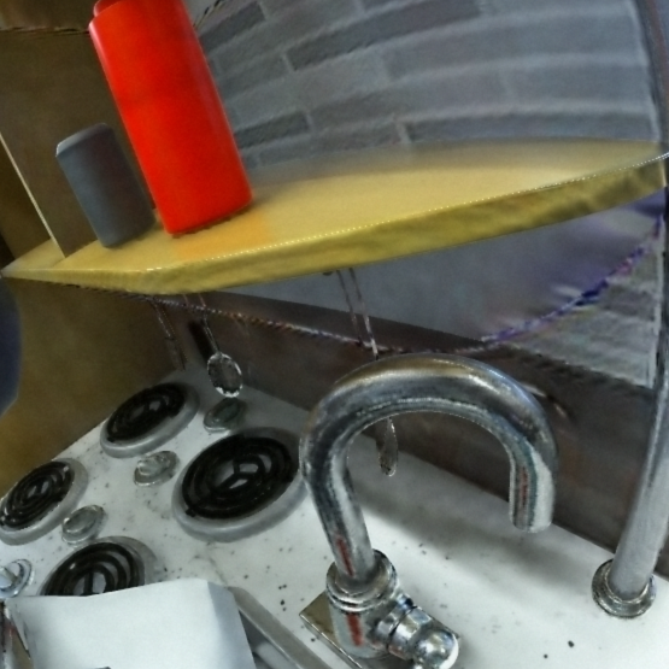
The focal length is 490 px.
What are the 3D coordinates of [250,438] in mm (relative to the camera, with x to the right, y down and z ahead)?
(-77, 95, 435)

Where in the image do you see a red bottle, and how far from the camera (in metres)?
(133, 13), 0.127 metres

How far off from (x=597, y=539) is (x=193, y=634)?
28.4cm

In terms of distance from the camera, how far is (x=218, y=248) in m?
0.125

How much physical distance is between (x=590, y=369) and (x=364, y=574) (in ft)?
0.460

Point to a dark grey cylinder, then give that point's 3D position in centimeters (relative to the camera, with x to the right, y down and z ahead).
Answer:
(94, 152), at (-9.3, -8.1, 17.7)

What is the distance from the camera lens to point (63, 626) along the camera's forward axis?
0.087 metres

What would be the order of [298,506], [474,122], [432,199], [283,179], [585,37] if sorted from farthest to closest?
[298,506], [283,179], [474,122], [585,37], [432,199]

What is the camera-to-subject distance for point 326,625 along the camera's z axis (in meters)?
0.250

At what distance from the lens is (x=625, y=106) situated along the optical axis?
0.449ft

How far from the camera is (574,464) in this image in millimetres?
264

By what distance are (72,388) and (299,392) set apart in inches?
11.86

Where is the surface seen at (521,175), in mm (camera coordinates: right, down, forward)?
(48, -41, 114)

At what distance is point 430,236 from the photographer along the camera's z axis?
0.342 ft

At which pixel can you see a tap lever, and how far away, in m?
(441, 650), 0.191 m

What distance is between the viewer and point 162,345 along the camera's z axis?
63.0cm

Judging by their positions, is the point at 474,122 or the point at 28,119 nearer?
the point at 474,122

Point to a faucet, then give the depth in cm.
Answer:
(356,564), 20.0 cm

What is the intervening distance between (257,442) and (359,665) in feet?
0.791

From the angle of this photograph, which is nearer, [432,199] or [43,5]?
[432,199]

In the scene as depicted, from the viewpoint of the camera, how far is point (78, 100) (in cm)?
23.9
